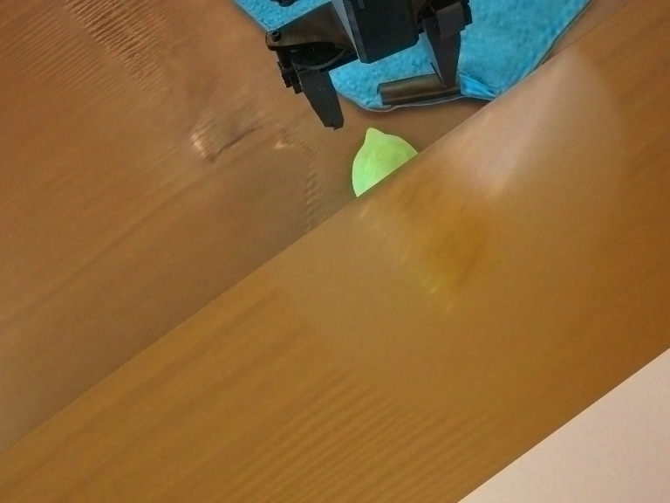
What's the camera depth reading for the surface at (225, 449)? Spell it out.
Three hundred thirty-five millimetres
Checking: how far is the surface at (247, 227) from my camera right now? Spell it out.
Four hundred eighty-five millimetres
How far away does the surface at (23, 242) sit from the point where this was shot? Spell it out.
Five hundred one millimetres
Which is more close to camera, the surface at (150, 91) or the surface at (348, 482)?
The surface at (348, 482)
